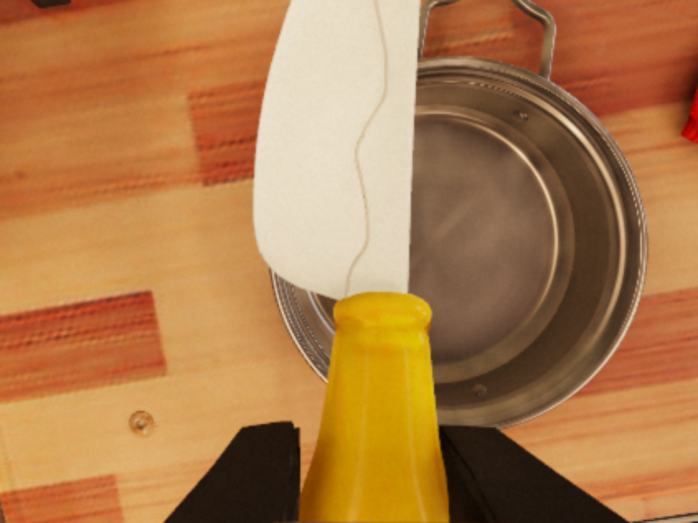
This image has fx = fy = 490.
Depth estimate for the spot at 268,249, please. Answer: That's 7.9 cm.
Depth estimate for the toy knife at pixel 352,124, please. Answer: That's 7.9 cm.
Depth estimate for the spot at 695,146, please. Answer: That's 16.3 cm.
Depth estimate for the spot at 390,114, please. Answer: That's 7.9 cm.
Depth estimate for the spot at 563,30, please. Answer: That's 15.6 cm.
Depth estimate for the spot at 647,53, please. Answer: That's 15.9 cm.
